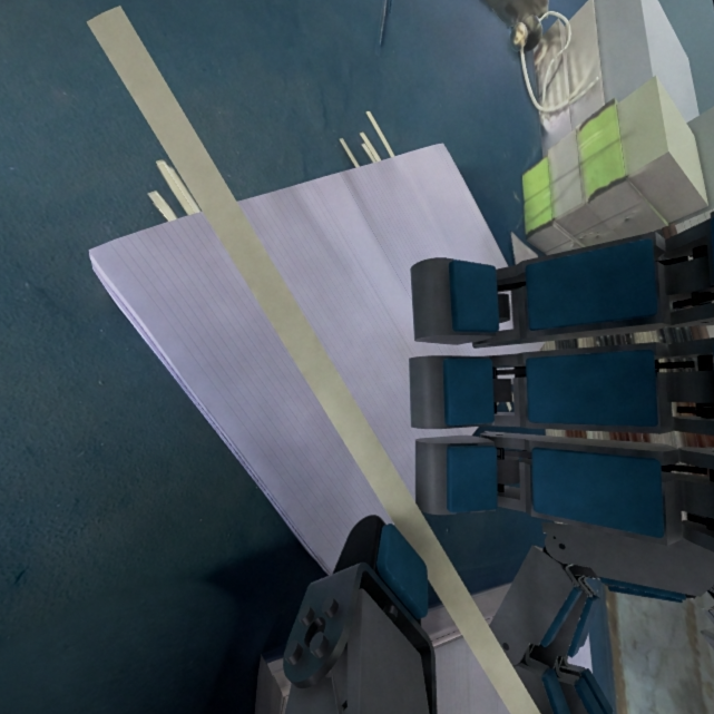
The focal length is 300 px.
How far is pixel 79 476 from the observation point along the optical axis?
272mm

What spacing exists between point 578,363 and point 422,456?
2.25 inches

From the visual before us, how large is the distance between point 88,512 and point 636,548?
0.420m

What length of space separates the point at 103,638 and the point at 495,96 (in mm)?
1304

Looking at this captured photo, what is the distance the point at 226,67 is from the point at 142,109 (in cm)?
52.9

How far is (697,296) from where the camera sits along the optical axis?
0.300ft

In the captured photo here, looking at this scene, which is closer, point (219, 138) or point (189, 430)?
point (189, 430)

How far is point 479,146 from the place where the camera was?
2.609 feet

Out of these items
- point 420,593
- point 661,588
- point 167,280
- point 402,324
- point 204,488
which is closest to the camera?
point 420,593

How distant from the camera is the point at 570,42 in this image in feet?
3.315

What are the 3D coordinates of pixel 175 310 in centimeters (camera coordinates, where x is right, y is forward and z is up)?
(-16.9, 27.1, 3.9)

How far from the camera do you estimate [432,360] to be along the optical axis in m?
0.099

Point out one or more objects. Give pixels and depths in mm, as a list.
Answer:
- long thin strip [363,452]: 97 mm

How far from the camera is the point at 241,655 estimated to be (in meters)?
0.301

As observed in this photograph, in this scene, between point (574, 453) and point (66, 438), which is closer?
point (574, 453)

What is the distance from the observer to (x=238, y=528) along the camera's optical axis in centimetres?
33.1

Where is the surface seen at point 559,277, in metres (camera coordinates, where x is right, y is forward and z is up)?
(0.063, 0.099, 0.023)

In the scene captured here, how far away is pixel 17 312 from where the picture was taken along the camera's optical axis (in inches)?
11.03
